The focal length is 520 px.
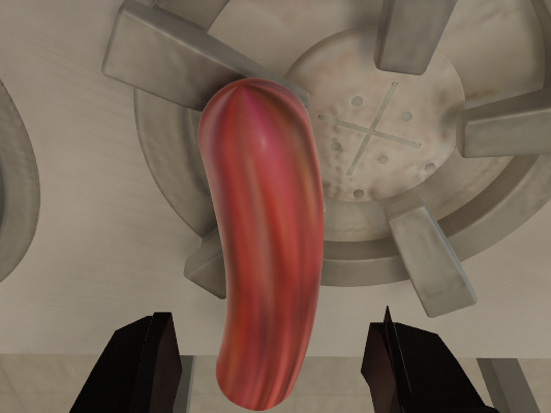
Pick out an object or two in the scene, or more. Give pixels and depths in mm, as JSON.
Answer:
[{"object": "toy hot dog", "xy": [281, 236], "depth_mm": 116}]

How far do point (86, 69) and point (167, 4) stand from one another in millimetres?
36

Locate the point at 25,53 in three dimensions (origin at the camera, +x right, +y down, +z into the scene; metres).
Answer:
(-0.068, -0.042, 0.141)

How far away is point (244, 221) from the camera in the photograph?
11.5 cm

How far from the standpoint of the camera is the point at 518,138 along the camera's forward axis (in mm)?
132

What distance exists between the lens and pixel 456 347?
0.741 feet

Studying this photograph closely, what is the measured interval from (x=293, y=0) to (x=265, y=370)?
0.100 meters

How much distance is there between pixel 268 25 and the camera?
0.444 ft

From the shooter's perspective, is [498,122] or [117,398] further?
[498,122]

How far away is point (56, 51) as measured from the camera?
0.462 ft

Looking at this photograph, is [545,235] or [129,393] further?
[545,235]

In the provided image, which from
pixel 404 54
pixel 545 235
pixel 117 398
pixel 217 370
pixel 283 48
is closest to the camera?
pixel 117 398

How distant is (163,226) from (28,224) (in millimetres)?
46

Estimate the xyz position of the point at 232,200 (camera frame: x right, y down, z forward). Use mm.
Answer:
(-9, -1, 112)

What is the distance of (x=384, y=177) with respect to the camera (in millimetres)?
153

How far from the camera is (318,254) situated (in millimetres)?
128

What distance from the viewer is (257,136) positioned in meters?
0.103

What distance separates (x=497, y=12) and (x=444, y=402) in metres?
0.098
